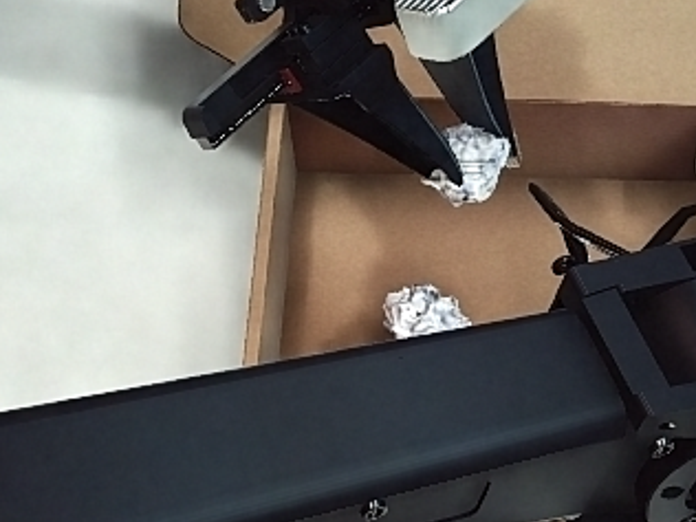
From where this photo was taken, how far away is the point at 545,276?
83.3 cm
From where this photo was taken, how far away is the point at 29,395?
82.0 cm
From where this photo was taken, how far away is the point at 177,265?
85.1 cm
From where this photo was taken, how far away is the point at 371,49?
66.2 cm
